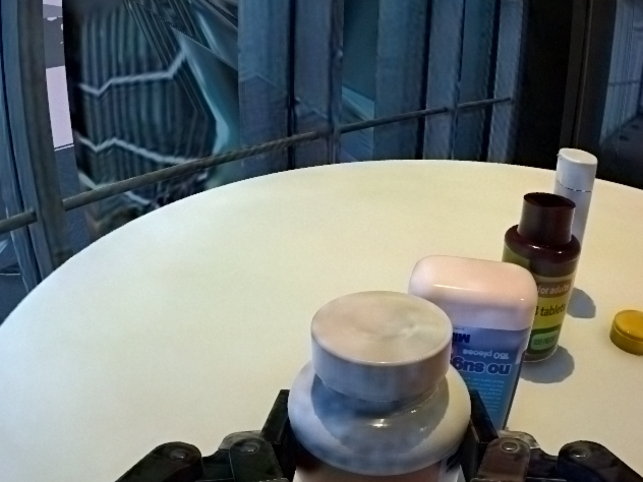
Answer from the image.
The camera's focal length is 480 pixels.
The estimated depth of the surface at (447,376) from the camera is 5.4 inches.
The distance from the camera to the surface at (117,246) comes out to 18.7 inches.
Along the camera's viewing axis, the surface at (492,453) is 4.2 inches out.
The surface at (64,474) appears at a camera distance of 8.2 inches.
